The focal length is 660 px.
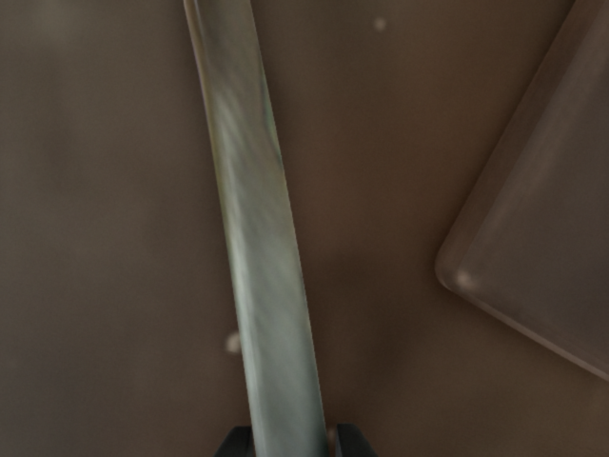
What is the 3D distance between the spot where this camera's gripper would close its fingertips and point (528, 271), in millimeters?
52

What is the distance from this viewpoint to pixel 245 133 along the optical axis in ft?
0.294

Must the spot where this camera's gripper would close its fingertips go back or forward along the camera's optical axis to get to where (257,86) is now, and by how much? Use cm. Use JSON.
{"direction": "back", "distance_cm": 1.8}

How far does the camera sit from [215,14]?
0.286 ft

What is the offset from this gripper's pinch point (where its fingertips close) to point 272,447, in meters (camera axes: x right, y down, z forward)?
(-0.003, -0.005, -0.014)

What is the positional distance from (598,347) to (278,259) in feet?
0.230

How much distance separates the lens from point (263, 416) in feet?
0.307

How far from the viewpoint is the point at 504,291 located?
0.118 meters

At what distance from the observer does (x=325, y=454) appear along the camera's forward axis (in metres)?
0.099

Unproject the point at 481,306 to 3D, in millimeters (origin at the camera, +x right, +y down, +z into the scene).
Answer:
(33, 14, 122)

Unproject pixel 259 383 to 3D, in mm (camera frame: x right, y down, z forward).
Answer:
(-6, 22, 93)

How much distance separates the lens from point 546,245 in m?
0.118

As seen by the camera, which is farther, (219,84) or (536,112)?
(536,112)

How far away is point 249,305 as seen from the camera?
0.092 m

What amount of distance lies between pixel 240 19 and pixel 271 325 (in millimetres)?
42

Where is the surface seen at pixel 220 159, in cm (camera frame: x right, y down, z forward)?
(-1.1, -0.9, 8.9)

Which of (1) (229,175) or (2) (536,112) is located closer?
(1) (229,175)

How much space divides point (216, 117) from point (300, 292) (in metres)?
0.028

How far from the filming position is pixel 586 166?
116 mm

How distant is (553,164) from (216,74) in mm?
62

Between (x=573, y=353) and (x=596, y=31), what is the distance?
5.9 cm

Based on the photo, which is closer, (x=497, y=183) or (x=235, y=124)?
(x=235, y=124)

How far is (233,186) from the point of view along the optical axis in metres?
0.089
